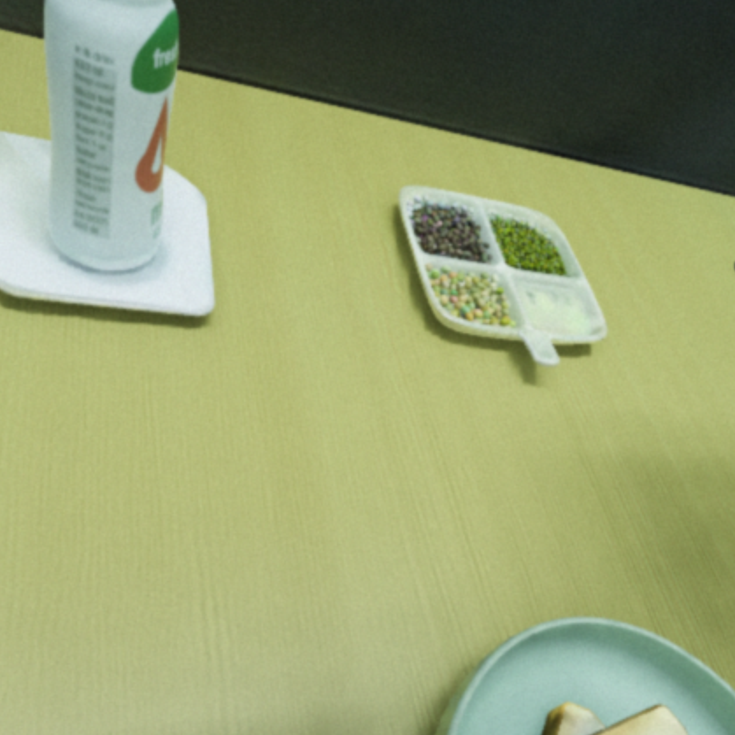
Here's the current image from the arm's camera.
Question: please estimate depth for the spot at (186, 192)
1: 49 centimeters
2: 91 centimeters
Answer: 1: 49 centimeters

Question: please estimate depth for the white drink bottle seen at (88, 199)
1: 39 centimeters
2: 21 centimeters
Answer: 1: 39 centimeters

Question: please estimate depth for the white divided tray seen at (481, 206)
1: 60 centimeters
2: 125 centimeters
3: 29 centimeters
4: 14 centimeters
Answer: 1: 60 centimeters

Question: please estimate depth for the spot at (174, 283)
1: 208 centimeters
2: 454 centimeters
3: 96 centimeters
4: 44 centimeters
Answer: 4: 44 centimeters

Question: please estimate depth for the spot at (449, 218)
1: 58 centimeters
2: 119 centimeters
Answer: 1: 58 centimeters

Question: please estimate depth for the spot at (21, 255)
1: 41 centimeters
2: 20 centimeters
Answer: 1: 41 centimeters

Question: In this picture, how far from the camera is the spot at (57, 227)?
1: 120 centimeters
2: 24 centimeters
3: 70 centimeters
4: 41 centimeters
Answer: 4: 41 centimeters

